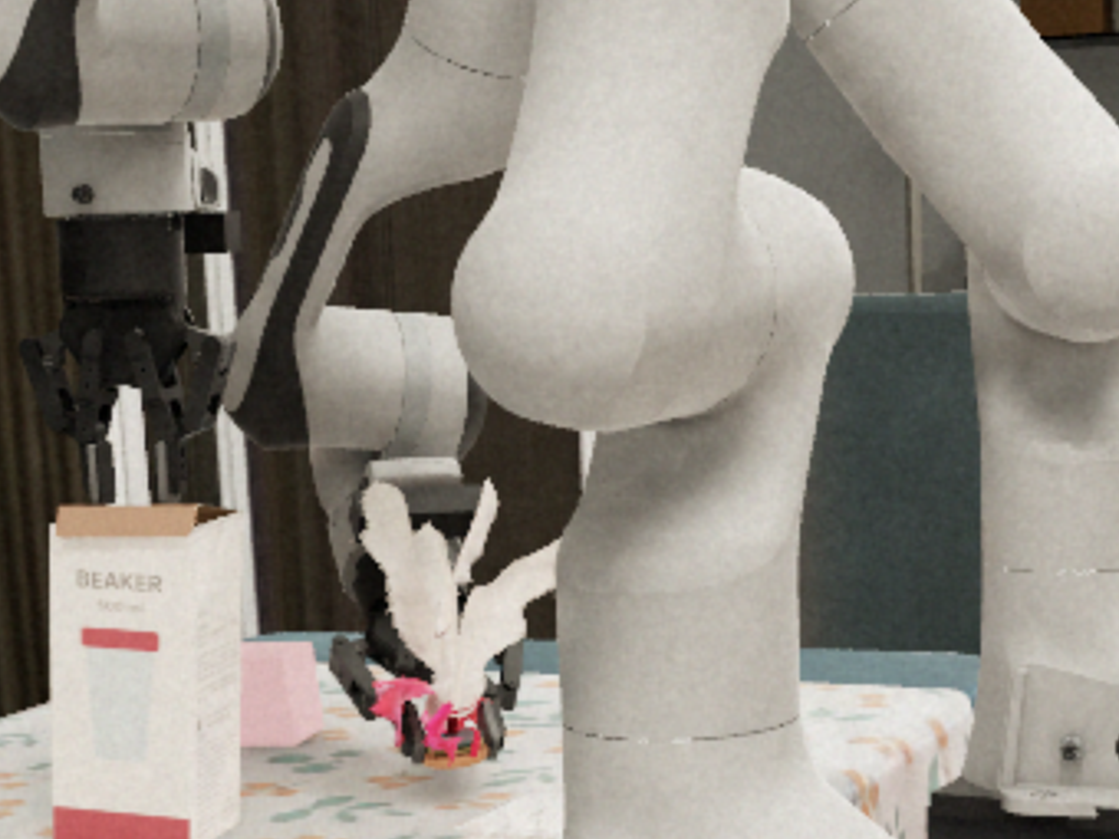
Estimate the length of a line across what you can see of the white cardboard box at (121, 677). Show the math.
Actual span ≈ 11.8 cm
Endpoints: (49, 677), (239, 677)
Span in pixels = 239 - 49 = 190 px
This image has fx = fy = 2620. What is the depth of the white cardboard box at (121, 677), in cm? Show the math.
Distance = focal length * actual span / span in pixels = 2620 * 11.8 / 190 = 162.7 cm
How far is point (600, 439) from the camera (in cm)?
122.0
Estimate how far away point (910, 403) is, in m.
2.691
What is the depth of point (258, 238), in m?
2.908
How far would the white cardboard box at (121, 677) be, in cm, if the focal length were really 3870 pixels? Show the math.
Distance = focal length * actual span / span in pixels = 3870 * 11.8 / 190 = 240.3 cm
